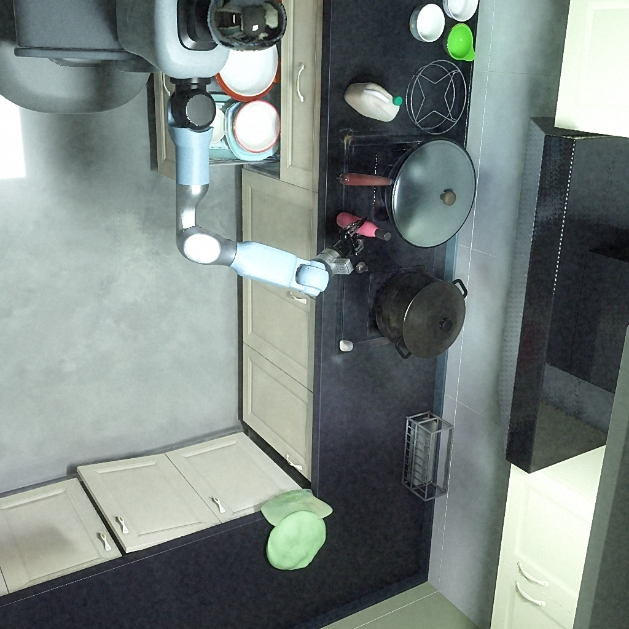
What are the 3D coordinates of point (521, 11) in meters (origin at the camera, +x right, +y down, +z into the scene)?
(0.637, -0.933, 2.333)

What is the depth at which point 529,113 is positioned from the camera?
2.370 m

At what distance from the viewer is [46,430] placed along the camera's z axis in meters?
2.979

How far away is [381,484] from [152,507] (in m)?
0.887

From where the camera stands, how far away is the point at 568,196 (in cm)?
180.8

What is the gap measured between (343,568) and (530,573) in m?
0.997

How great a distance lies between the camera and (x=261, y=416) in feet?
10.436

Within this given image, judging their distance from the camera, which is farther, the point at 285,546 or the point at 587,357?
the point at 285,546

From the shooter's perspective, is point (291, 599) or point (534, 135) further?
point (291, 599)

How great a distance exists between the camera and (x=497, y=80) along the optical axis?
2.457 meters

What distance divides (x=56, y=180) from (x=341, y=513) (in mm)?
1629

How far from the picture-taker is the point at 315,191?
2.528 meters

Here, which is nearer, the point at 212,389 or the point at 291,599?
the point at 291,599

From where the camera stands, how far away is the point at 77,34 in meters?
2.097

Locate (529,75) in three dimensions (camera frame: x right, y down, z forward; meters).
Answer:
(0.666, -0.740, 2.346)

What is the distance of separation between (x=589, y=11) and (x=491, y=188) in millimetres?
870

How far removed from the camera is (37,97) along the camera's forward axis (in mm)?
2354

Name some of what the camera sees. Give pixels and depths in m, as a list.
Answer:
- pale green bag (289,530): 2.698 m
- metal draining rack (424,450): 2.943 m
- wire pot stand (430,64): 2.496 m
- dark grey stockpot (427,332): 2.495 m
